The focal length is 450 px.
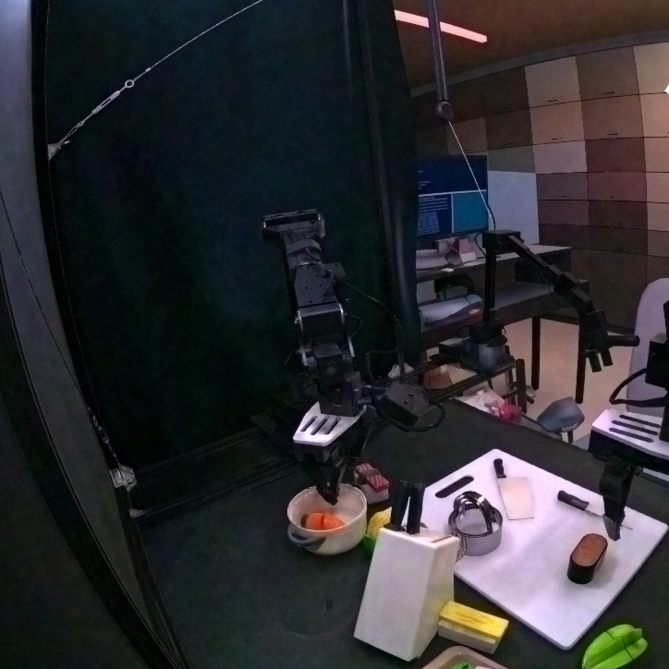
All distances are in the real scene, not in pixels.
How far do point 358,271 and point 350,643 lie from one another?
82.3 cm

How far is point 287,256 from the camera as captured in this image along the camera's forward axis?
0.621 meters

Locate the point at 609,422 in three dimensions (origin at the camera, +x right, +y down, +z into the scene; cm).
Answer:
(22.9, 7.1, 32.0)

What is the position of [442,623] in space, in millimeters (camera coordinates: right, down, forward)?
(112, 319, 412)

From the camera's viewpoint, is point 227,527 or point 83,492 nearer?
point 83,492

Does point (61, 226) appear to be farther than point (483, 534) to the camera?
Yes

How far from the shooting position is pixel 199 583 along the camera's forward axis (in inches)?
21.84

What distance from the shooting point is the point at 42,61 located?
60.3cm

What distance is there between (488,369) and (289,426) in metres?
0.542

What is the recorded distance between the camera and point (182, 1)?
0.745 metres

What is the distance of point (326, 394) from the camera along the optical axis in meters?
0.513

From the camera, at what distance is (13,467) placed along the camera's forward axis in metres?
0.206

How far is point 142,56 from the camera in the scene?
73.2 centimetres

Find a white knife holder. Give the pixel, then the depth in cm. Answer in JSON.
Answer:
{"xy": [412, 589], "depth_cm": 39.5}

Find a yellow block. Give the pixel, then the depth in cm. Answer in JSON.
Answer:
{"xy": [465, 616], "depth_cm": 40.4}

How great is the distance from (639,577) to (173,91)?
1143mm

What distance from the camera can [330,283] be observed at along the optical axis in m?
0.506

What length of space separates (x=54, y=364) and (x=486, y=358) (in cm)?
97.3

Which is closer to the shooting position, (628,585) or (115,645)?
(115,645)
